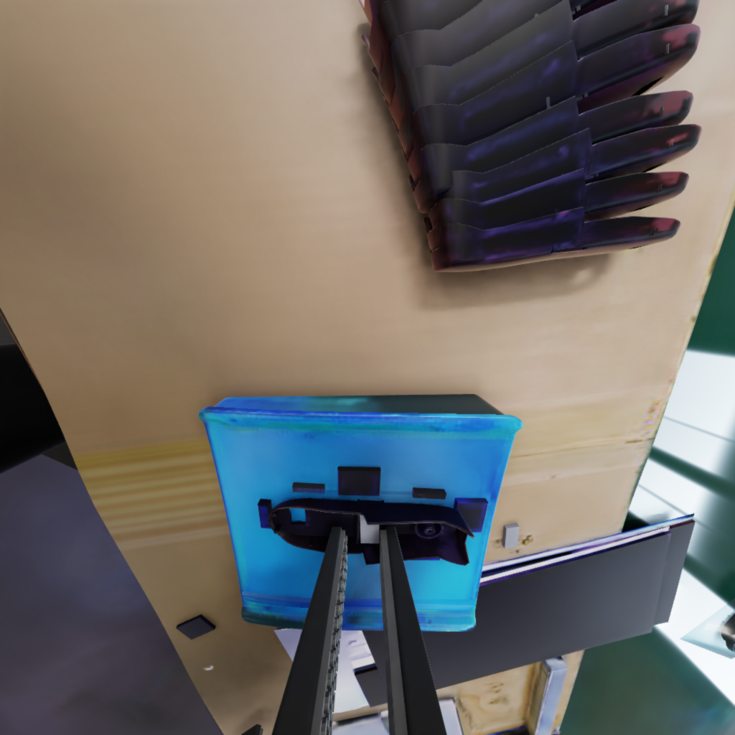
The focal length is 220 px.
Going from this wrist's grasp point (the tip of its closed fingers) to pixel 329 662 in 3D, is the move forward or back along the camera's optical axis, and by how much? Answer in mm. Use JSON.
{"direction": "back", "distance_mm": 44}

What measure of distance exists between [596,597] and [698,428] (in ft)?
0.526

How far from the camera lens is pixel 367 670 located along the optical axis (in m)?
0.190

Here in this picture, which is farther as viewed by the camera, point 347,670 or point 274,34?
point 347,670

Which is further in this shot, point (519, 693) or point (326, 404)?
point (519, 693)

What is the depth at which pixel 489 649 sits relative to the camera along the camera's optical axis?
0.195 meters

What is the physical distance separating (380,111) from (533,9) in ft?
0.165

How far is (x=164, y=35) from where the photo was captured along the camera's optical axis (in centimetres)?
7.9

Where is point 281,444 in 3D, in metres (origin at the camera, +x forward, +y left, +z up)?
(0.108, 0.043, -0.038)

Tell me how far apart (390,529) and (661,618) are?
32.5 cm

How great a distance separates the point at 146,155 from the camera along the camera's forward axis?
0.287ft

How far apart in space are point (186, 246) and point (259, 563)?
17.8cm

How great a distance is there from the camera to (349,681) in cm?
19.4

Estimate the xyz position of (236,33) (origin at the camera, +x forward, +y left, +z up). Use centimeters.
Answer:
(8.0, 4.8, 12.2)

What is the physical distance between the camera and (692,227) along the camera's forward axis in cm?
11.2

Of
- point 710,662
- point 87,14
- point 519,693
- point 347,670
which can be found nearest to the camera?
point 87,14

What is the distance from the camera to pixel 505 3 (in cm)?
6.4

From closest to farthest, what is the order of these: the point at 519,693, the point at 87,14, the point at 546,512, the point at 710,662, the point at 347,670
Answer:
the point at 87,14 < the point at 546,512 < the point at 347,670 < the point at 519,693 < the point at 710,662

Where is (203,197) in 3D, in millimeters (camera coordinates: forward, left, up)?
(93, 69, 72)

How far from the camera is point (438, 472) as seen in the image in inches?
4.44

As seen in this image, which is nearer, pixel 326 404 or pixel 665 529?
pixel 326 404

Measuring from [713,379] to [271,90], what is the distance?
30.9 centimetres

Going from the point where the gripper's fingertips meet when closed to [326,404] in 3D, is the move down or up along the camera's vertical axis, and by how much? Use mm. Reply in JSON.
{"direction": "up", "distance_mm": 70}

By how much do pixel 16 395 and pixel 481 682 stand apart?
1.971ft

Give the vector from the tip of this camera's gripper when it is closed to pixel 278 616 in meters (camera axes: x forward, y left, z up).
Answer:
(0.035, 0.056, -0.071)

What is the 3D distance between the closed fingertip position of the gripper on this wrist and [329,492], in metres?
0.031

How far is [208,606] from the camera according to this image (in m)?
0.160
